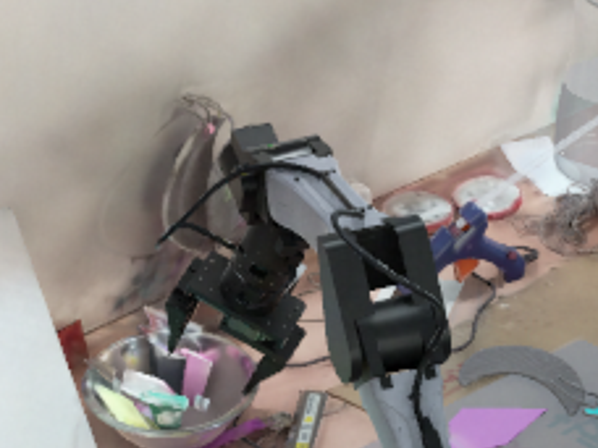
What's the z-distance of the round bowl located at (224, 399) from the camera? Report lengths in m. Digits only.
3.98

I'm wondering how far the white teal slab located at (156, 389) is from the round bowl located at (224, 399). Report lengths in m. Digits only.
0.07

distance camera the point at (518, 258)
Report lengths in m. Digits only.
4.16

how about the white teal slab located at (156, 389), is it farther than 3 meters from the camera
Yep

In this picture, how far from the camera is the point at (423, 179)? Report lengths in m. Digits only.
4.34

